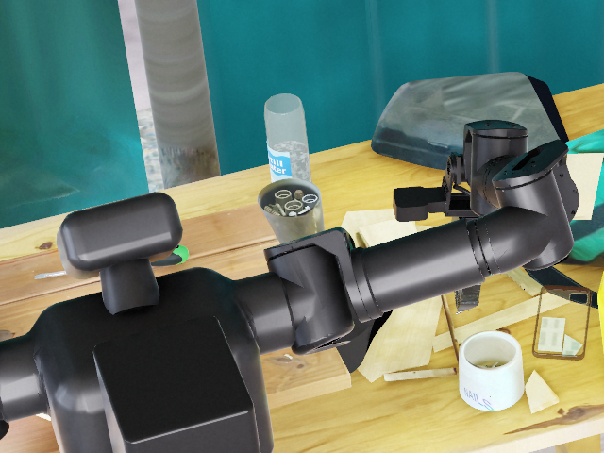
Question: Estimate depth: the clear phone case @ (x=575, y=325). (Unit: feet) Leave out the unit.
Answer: 11.4

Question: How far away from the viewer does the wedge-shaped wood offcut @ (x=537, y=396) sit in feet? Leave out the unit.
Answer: 10.9

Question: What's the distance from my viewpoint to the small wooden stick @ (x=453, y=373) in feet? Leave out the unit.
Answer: 11.1

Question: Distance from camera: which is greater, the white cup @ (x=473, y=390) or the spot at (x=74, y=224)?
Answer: white cup @ (x=473, y=390)

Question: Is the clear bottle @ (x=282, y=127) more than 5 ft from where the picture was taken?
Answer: yep

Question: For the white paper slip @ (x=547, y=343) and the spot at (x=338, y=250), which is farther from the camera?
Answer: white paper slip @ (x=547, y=343)

